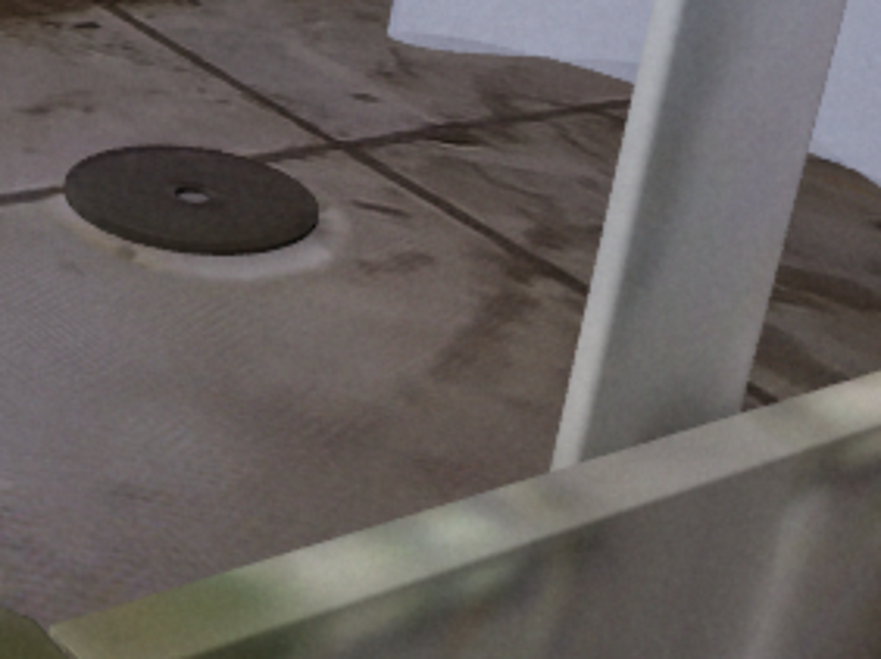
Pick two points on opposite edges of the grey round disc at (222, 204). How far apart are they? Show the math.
True span ≈ 8.3 cm
Edge pixels: (66, 182), (318, 218)
Span in pixels = √((318 - 66)² + (218 - 182)²) = 255 px
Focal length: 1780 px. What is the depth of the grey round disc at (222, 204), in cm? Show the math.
Distance from the camera = focal length · true span / span in pixels = 1780 · 8.3 / 255 = 57.9 cm
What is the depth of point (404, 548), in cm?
26.9
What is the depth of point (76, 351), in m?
0.48
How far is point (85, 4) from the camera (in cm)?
77.1
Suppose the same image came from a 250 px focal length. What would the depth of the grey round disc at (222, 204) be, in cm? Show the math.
Distance from the camera = focal length · true span / span in pixels = 250 · 8.3 / 255 = 8.1 cm
